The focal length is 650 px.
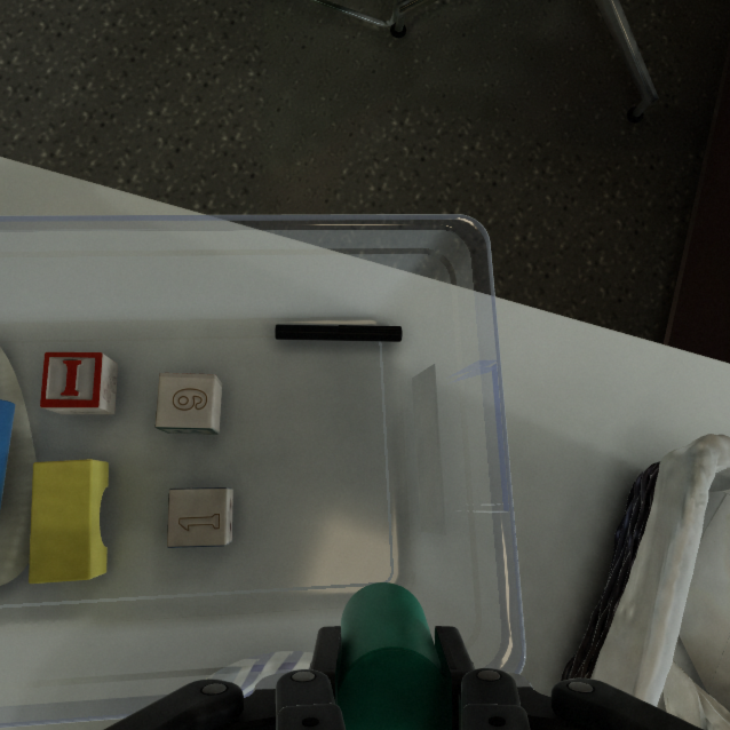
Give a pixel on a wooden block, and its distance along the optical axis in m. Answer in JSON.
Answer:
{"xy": [209, 523], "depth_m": 0.334}

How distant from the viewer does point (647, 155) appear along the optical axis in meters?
1.275

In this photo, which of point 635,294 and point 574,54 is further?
point 574,54

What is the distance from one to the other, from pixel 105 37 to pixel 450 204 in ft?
2.367

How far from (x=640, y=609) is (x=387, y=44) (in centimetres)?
121.9

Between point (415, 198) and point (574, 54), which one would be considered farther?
point (574, 54)

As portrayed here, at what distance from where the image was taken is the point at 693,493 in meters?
0.304

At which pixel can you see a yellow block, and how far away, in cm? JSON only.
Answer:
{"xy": [58, 486], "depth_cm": 33.1}

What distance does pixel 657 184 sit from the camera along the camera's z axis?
4.146ft

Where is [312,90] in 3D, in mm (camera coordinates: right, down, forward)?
(-100, -524, 1236)

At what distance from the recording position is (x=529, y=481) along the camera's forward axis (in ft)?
1.267

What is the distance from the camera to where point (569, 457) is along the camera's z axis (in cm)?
39.1

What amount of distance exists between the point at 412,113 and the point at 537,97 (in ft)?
0.836

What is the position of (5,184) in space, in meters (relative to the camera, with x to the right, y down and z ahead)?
(-0.219, -0.109, 0.393)

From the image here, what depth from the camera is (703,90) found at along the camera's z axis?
1.316 m

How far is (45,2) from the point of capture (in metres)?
1.221

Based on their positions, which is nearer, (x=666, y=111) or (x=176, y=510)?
(x=176, y=510)

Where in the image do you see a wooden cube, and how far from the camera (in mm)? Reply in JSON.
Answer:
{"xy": [200, 403], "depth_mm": 345}

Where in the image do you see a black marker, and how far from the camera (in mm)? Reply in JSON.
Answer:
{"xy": [390, 336], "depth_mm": 384}

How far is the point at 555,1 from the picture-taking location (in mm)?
1326

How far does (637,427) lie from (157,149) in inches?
41.38
